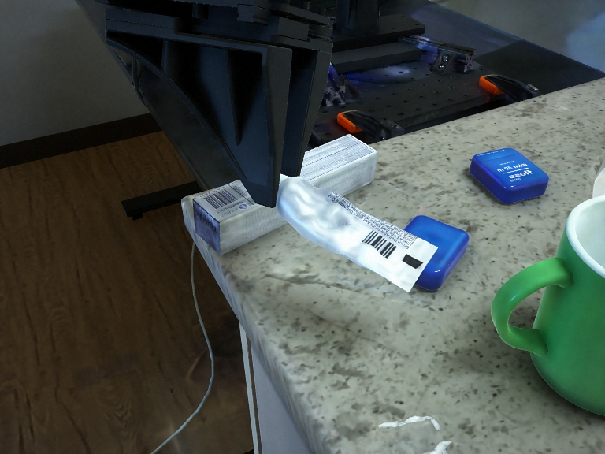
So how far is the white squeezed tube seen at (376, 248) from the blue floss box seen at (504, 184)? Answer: Around 185 mm.
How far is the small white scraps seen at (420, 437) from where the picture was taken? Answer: Around 256 mm.
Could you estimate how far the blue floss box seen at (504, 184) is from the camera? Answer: Around 395 mm.
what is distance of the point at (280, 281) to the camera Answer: Around 341 mm.
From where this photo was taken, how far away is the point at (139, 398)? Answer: Around 1249 mm.
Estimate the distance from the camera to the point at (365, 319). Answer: Around 315 mm.
